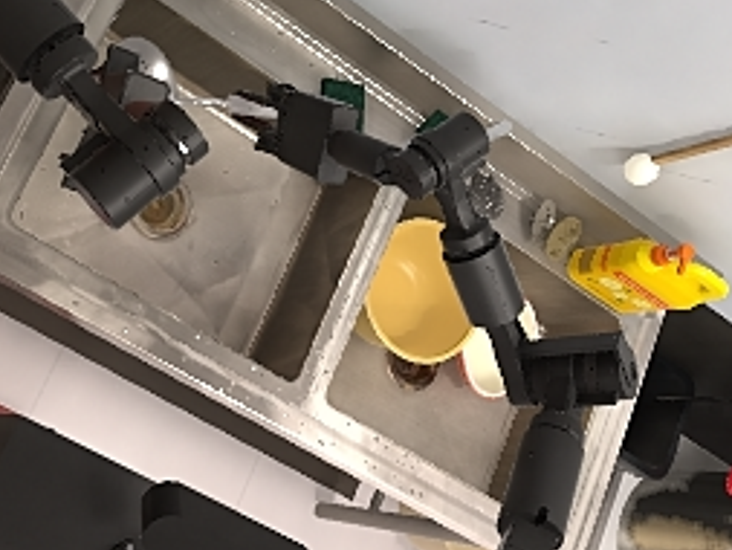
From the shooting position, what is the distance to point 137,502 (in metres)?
1.049

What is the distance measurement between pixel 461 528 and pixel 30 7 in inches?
48.02

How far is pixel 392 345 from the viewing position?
1969mm

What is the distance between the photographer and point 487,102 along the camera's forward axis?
189.1 centimetres

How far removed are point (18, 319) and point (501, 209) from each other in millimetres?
991

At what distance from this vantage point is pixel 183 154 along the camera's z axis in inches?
38.41

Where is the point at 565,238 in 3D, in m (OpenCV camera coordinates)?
(0.333, -0.061, 2.054)

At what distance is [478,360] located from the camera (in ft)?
7.252

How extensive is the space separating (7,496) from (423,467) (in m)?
0.996

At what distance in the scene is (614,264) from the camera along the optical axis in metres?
1.991

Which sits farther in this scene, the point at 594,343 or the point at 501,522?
the point at 594,343

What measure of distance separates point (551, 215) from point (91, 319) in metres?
0.837

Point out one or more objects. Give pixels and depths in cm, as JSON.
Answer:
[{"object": "yellow detergent bottle", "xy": [661, 288], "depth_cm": 198.7}, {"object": "long thin rod", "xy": [643, 172], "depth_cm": 186.8}]

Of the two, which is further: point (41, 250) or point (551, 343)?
point (41, 250)

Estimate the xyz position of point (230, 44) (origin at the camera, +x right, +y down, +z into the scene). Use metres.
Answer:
(-0.201, -0.340, 1.776)

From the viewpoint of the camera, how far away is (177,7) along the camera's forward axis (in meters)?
1.735

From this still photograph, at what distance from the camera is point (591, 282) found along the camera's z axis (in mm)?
2067

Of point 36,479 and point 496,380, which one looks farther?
point 496,380
